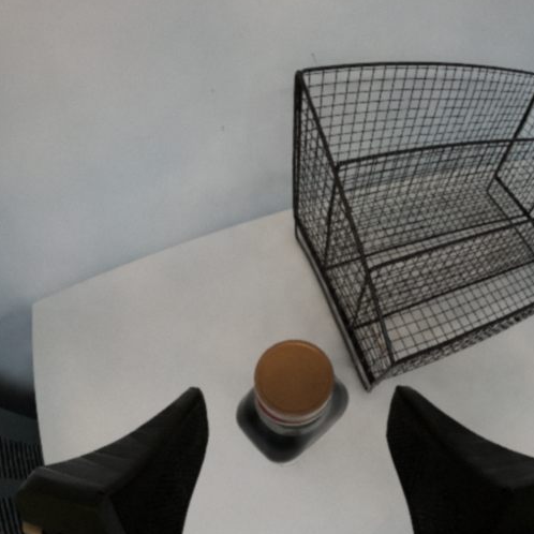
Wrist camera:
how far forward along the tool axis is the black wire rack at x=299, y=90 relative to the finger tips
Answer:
213 mm.
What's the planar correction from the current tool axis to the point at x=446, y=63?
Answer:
Right by 155 mm, up by 224 mm.
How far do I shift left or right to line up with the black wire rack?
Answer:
Right by 4 mm.
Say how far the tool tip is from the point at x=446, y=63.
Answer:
362 mm.
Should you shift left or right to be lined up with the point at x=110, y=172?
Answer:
Left.
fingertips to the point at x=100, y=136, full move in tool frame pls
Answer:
Left by 188 mm, up by 142 mm, forward by 213 mm.
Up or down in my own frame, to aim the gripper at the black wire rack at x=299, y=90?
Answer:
Up.
